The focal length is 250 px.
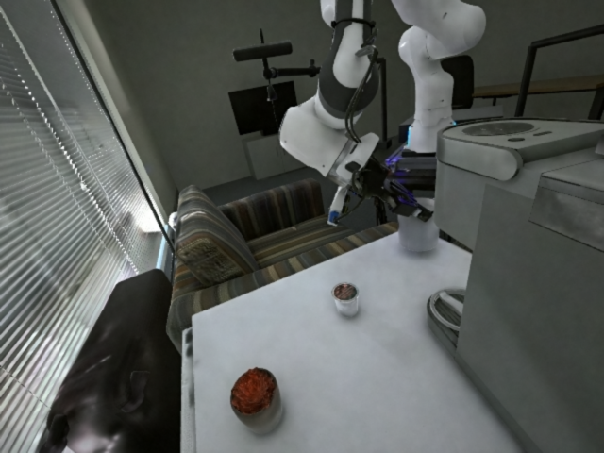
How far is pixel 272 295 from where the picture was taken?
0.552 metres

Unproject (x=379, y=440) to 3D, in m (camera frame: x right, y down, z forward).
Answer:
(0.092, 0.253, 0.299)

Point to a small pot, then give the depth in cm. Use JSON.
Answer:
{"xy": [254, 396], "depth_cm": 31.0}

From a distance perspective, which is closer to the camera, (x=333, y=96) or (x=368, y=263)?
(x=333, y=96)

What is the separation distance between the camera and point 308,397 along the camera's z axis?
0.355 metres

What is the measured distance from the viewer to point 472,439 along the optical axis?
0.286m

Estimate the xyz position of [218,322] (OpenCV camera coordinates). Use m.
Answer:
(-0.169, 0.194, 0.511)

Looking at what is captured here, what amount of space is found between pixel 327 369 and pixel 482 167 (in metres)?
0.337

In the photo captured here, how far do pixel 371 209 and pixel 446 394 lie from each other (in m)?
2.101

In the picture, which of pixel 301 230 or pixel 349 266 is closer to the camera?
pixel 349 266

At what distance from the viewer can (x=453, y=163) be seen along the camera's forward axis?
265 millimetres

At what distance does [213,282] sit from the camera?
0.724m

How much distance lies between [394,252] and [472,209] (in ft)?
1.199

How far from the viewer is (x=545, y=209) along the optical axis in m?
0.188

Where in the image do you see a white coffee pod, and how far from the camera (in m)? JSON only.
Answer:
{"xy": [343, 296], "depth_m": 0.450}

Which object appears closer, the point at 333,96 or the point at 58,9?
the point at 333,96

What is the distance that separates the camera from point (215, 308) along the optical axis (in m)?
0.549

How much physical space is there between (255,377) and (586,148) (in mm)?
412

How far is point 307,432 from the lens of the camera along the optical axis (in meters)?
0.319
